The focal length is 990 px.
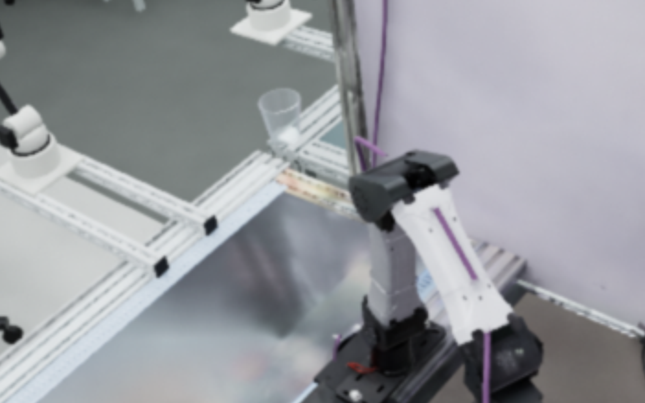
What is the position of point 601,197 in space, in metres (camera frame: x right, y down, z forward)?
(0.407, -0.004, 1.486)

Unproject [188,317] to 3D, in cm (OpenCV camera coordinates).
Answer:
(-22.7, 19.6, 165.7)

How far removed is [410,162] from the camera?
1229mm

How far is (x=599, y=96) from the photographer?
138.8 centimetres

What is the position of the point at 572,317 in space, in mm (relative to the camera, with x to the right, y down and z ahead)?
(386, 180, 1556)

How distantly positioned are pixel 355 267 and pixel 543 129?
40.7 cm

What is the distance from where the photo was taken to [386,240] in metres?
1.264

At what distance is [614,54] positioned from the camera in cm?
133.5

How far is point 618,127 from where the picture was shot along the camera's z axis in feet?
4.584

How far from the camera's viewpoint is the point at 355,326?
5.208 feet

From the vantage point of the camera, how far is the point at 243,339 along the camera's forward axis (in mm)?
1602

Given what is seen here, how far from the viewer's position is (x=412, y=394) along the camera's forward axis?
58.55 inches

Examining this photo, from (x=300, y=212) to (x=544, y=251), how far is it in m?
0.455

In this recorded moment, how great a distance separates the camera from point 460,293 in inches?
44.70

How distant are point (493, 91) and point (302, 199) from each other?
1.608 ft
